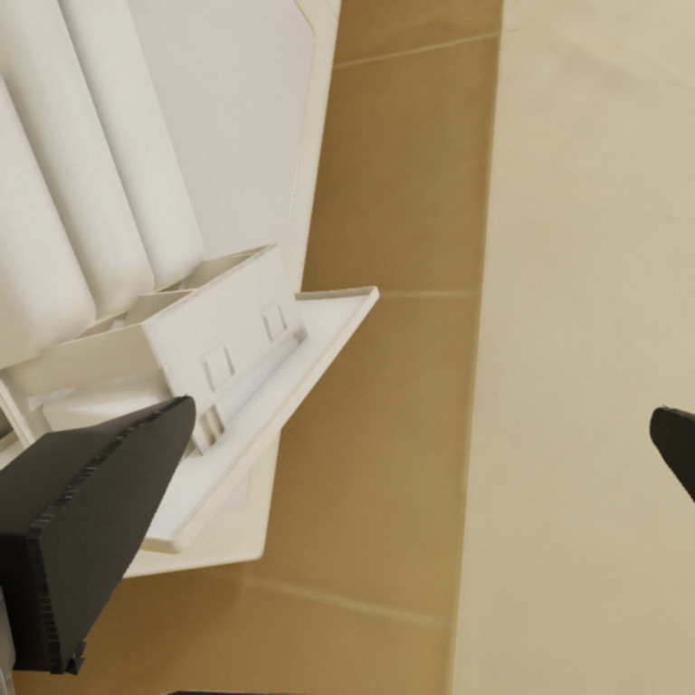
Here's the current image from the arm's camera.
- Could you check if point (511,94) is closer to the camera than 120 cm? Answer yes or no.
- Yes.
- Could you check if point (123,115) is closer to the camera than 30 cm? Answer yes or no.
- Yes.
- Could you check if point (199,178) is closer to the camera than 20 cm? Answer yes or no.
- No.
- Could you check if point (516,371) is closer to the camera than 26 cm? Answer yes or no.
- No.
